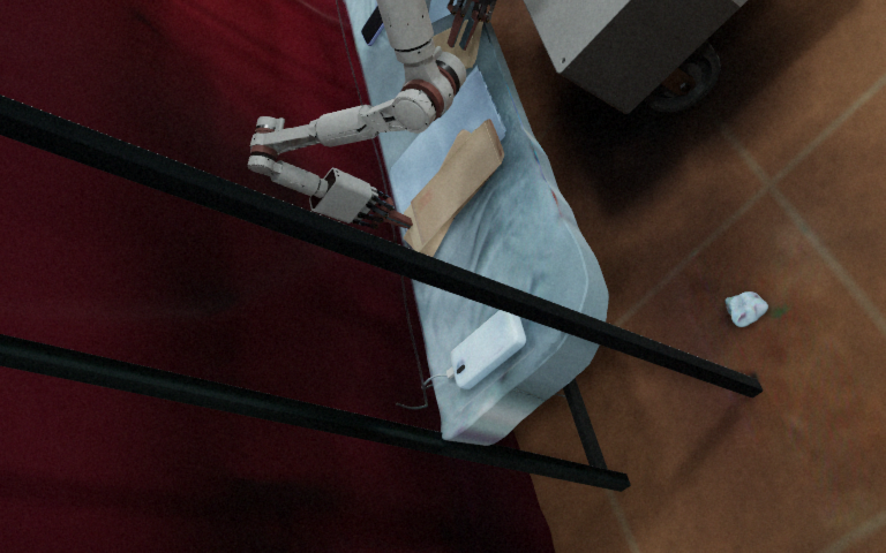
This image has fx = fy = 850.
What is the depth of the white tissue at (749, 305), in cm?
151.1
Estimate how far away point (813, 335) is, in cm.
145.6
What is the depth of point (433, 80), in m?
1.27
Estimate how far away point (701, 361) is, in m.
1.41
